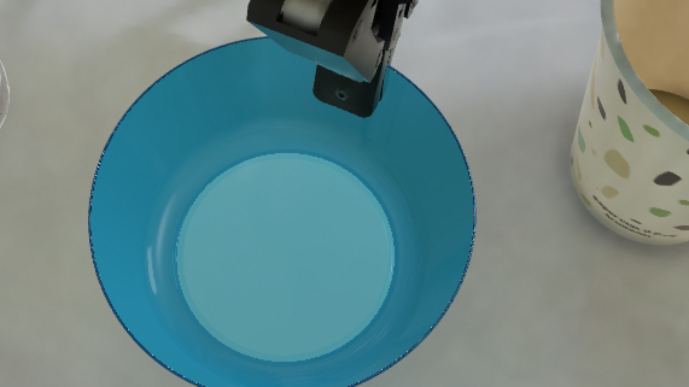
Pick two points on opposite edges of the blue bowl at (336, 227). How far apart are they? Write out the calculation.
Physical size: about 12.1 cm
Edge pixels: (93, 181), (468, 267)
Apparent size = sqrt((468 - 93)^2 + (267 - 181)^2) = 385 px
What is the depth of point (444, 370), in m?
0.34
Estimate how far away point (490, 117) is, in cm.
38.3
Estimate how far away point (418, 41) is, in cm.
39.8
